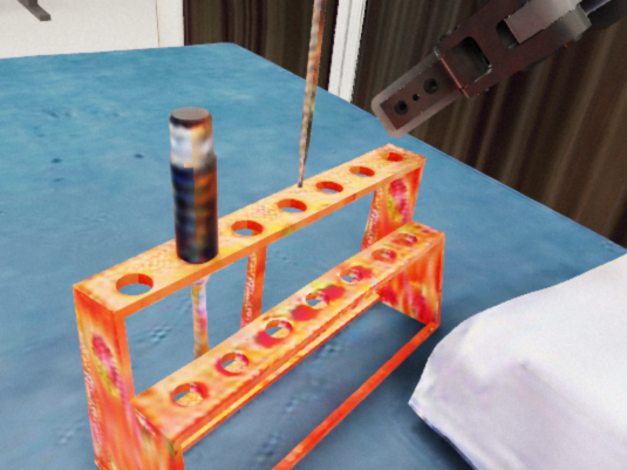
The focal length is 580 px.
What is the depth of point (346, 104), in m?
0.607
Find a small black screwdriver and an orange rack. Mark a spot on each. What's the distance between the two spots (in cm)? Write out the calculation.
Small black screwdriver: at (190, 183), depth ≈ 17.3 cm
Orange rack: at (141, 433), depth ≈ 18.9 cm
Difference across the image ≈ 8.1 cm
Depth difference = 18.9 − 17.3 = 1.6 cm
Total distance = √(difference across the image² + depth difference²) = √(8.1² + 1.6²) = 8.3 cm
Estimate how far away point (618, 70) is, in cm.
46.9
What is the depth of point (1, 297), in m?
0.309
